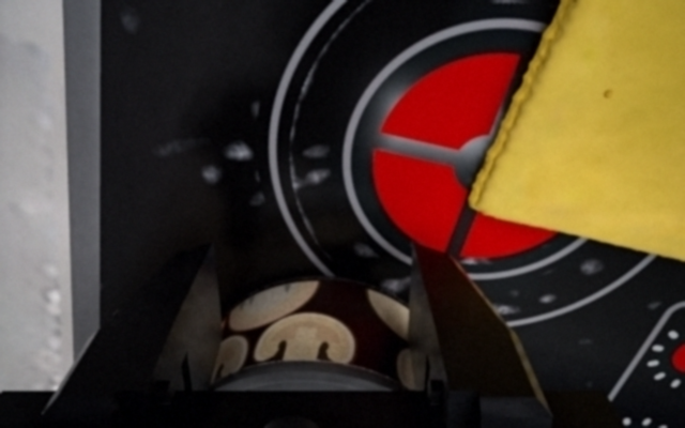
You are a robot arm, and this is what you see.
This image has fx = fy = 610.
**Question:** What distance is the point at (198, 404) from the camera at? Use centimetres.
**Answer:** 9.8 centimetres or so.

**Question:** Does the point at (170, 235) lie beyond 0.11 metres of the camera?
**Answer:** Yep.

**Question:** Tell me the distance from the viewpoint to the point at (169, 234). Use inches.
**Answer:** About 5.8 inches.

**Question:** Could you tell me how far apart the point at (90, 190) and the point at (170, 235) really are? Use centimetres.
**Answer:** roughly 2.1 centimetres

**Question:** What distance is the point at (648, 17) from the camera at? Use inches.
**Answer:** The depth is 4.3 inches.

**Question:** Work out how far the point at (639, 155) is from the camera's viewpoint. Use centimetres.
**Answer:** I'd estimate 12.4 centimetres.

